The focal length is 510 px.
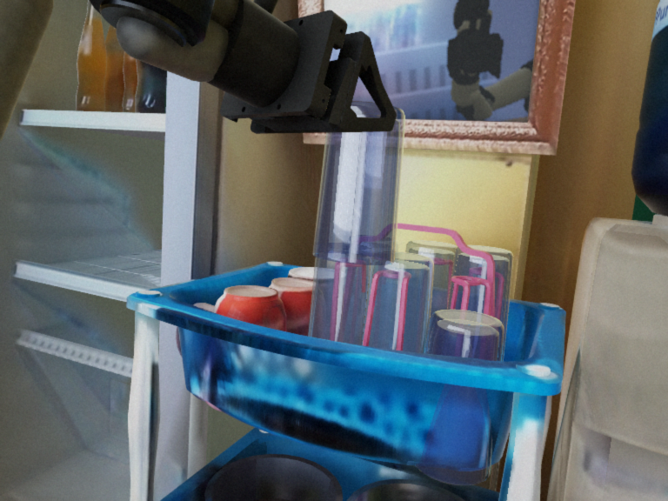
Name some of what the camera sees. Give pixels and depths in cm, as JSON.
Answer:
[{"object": "pink holder", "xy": [490, 262], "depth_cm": 51.9}, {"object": "clear glass", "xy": [362, 174], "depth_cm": 39.1}]

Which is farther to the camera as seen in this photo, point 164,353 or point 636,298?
point 164,353

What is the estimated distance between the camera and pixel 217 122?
0.682 metres

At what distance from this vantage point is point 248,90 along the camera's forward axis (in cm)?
32.2

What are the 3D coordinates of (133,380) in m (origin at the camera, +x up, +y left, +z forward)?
(-0.134, 0.206, 0.525)

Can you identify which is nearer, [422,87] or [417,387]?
[417,387]

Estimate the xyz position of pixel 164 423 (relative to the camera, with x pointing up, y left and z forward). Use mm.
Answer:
(-246, 241, 728)

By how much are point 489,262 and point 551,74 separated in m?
0.279

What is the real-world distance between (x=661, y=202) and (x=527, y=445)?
0.418 m

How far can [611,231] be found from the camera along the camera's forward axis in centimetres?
57.4

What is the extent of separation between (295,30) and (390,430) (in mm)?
323

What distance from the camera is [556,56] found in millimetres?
624

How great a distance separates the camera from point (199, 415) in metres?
0.727

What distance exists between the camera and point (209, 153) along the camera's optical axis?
2.214 feet

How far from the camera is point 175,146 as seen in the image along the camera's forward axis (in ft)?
2.212

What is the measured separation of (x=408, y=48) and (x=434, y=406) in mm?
487

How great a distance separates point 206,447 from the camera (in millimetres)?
753

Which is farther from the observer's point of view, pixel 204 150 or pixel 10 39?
pixel 204 150
